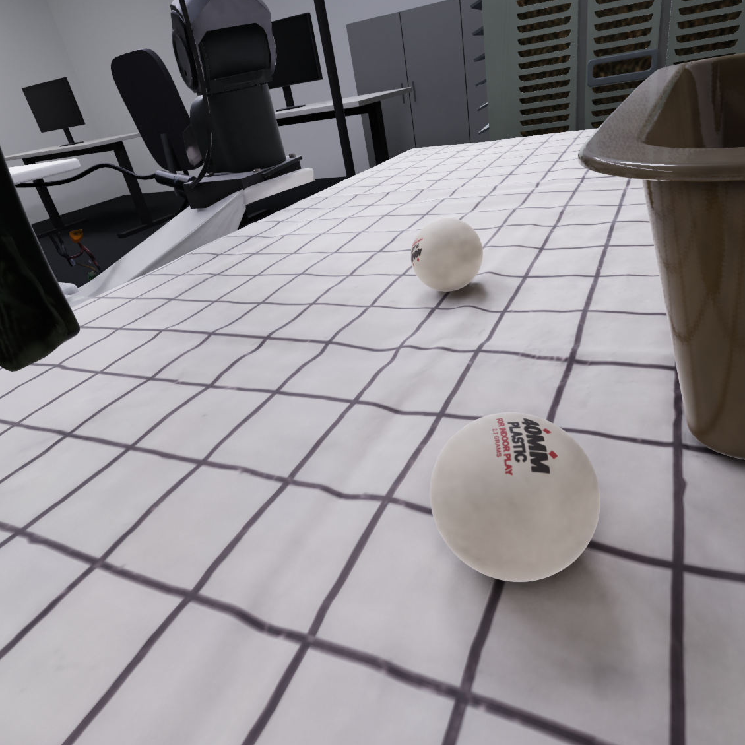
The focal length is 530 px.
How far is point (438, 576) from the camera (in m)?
0.137
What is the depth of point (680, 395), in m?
0.185
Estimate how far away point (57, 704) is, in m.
0.124
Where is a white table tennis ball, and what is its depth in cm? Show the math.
Position in the image: (499, 518)
Endpoints: (453, 435), (576, 558)
Apparent span = √((576 - 453)² + (558 - 435)²) = 174 px
Physical span ≈ 3.8 cm
Distance from the camera = focal length · physical span / apparent span = 530 · 3.8 / 174 = 11.6 cm
